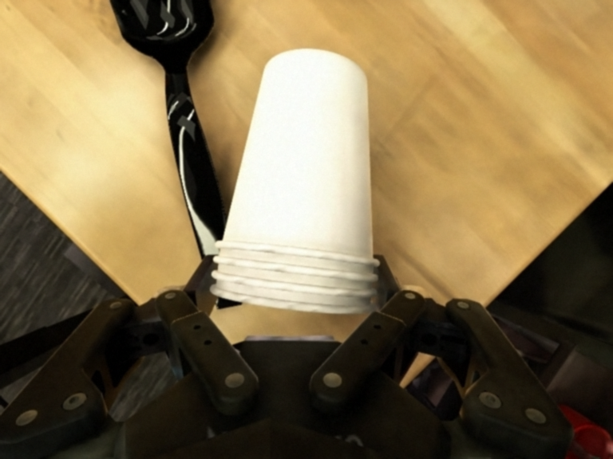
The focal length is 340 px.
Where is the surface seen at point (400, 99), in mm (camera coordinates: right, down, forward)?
(59, -83, 218)

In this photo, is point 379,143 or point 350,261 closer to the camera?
point 350,261

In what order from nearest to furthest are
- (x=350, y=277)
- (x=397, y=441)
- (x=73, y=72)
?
(x=397, y=441) < (x=350, y=277) < (x=73, y=72)

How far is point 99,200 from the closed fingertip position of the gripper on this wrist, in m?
0.131

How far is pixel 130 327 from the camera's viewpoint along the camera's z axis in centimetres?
12.6

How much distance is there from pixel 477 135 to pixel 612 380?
1.610 ft

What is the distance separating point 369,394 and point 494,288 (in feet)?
0.541

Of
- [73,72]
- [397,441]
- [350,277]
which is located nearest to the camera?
[397,441]

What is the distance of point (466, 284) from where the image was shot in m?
0.221

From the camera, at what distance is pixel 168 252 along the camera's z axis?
0.216 metres

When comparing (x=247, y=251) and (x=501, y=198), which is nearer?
(x=247, y=251)

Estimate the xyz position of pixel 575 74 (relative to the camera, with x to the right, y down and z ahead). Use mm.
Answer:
(172, -100, 220)

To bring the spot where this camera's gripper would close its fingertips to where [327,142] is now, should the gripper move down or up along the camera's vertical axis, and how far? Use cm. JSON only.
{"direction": "up", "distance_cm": 5.5}

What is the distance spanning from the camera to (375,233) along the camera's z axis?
21.9 cm

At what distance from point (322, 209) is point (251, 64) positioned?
0.129m

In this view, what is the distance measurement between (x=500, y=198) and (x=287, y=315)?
156mm

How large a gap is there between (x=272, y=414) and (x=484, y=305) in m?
0.183

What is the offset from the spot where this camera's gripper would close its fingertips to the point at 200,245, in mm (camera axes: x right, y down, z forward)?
(-59, -9, 22)

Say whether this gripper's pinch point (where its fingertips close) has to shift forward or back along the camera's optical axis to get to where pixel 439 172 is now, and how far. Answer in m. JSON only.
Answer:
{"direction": "forward", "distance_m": 0.030}

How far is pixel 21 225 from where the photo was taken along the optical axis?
1159mm

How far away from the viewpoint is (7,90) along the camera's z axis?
212 millimetres

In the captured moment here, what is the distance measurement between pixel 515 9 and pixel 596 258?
0.488 metres

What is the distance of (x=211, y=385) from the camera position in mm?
89

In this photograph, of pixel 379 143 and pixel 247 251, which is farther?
pixel 379 143

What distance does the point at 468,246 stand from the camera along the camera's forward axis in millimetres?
221

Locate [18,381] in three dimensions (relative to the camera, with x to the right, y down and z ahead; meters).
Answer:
(-0.984, 0.520, 1.173)

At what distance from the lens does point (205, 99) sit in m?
0.215
